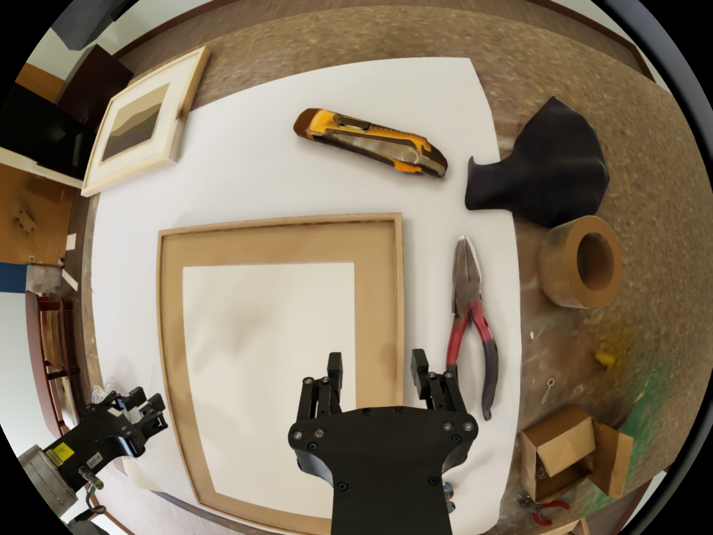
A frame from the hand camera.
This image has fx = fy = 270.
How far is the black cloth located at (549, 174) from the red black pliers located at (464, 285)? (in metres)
0.150 metres
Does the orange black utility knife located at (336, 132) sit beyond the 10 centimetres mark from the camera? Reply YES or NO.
YES
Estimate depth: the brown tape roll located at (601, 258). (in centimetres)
18.7 centimetres
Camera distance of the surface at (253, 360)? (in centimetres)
23.4 centimetres
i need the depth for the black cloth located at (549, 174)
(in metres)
0.211 metres
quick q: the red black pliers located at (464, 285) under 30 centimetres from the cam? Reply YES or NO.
YES
